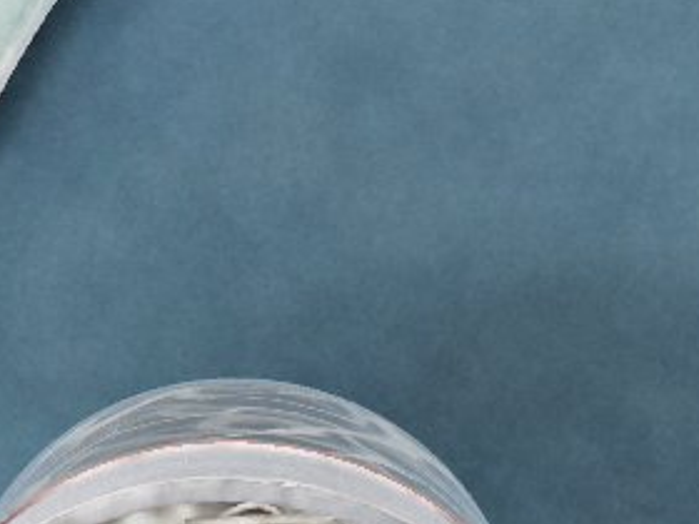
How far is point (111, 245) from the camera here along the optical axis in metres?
0.246

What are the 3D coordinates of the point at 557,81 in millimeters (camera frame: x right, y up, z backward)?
(33, 29, -245)

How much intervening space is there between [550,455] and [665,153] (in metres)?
0.054

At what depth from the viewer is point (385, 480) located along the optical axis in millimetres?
127

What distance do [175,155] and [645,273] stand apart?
0.079 metres

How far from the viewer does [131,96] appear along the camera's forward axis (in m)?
0.241

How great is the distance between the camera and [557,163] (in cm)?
24.7

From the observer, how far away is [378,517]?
0.389ft

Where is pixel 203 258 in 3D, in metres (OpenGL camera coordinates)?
(-0.024, 0.001, -0.247)

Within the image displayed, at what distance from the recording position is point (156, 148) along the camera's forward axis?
0.243 metres

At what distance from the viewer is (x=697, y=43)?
0.803 ft

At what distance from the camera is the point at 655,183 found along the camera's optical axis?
24.9cm
